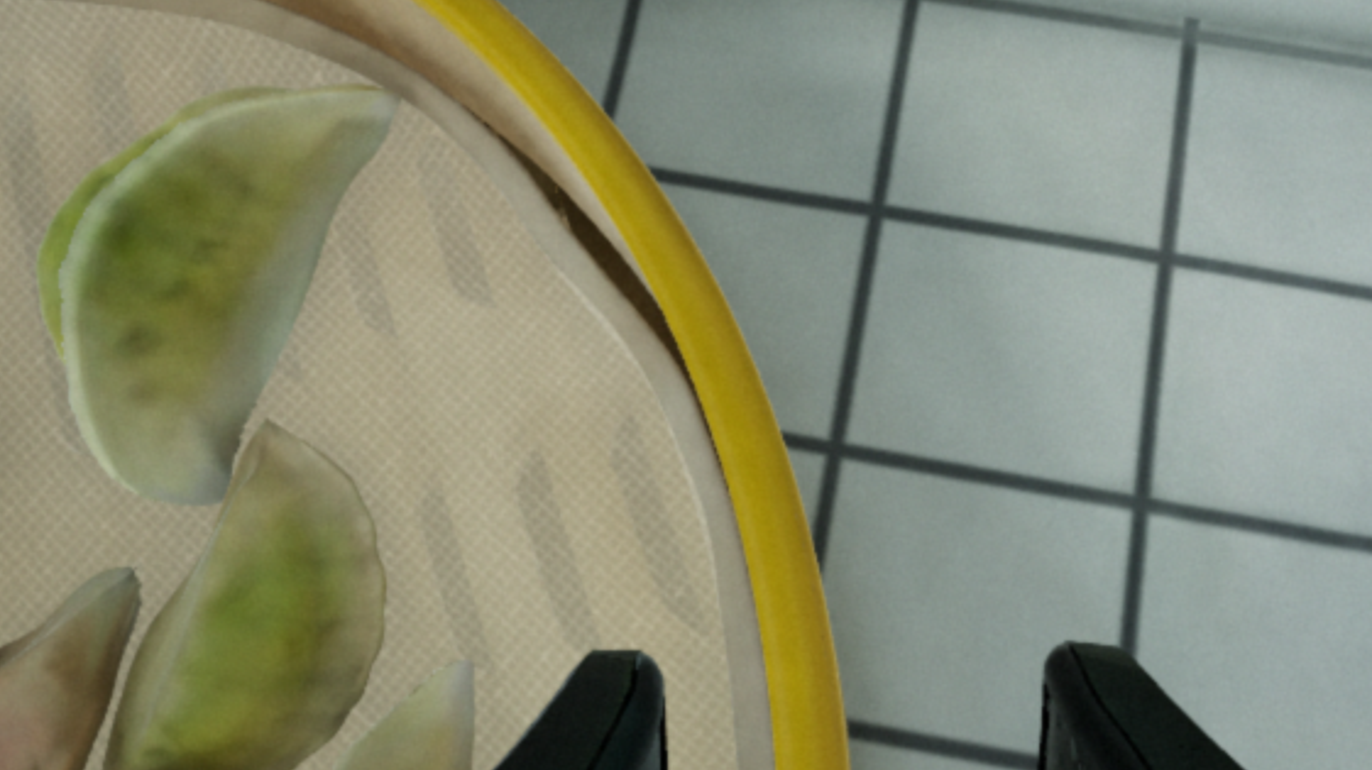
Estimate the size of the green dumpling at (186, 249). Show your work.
Real size ≈ 5.0 cm
Edges: (94, 454), (260, 86)
Size in the image = √((260 - 94)² + (454 - 86)²) = 404 px
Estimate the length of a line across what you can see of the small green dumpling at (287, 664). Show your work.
Real size ≈ 2.6 cm
Edges: (169, 601), (356, 702)
Size in the image = √((356 - 169)² + (702 - 601)²) = 213 px
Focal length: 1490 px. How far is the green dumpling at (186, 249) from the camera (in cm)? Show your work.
Depth = focal length · real size / size in the image = 1490 · 5.0 / 404 = 18.4 cm
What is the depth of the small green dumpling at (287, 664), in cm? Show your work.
Depth = focal length · real size / size in the image = 1490 · 2.6 / 213 = 18.2 cm
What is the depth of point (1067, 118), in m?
0.247
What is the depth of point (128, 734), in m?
0.180
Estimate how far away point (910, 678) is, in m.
0.217
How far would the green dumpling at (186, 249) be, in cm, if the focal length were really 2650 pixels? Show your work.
Depth = focal length · real size / size in the image = 2650 · 5.0 / 404 = 32.8 cm
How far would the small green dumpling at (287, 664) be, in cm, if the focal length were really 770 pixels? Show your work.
Depth = focal length · real size / size in the image = 770 · 2.6 / 213 = 9.4 cm
